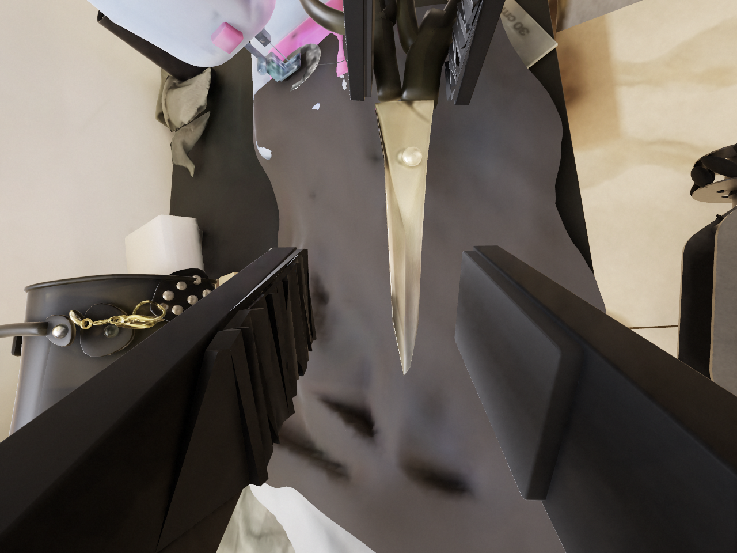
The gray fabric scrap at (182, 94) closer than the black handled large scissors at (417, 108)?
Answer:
No
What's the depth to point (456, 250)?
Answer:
0.233m
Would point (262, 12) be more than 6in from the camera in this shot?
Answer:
Yes
